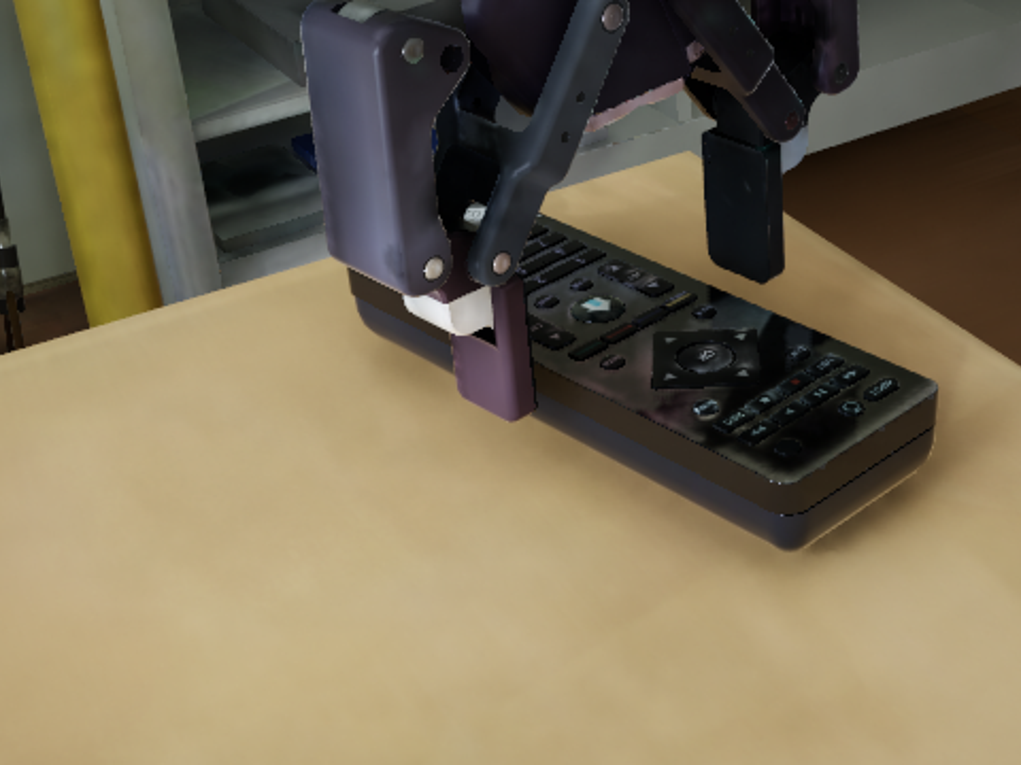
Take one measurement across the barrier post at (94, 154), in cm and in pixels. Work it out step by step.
Real size ≈ 6.2 cm
Opposite edges: (51, 164), (129, 146)
Size in pixels = √((129 − 51)² + (164 − 146)²) = 80 px
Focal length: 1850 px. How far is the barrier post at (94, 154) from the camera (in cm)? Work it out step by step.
Depth = focal length × real size / size in pixels = 1850 × 6.2 / 80 = 143.4 cm
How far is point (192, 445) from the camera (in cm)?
46.5
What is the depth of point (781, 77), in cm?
44.2
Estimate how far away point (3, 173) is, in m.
2.080
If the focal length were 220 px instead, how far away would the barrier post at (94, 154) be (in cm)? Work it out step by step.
Depth = focal length × real size / size in pixels = 220 × 6.2 / 80 = 17.1 cm
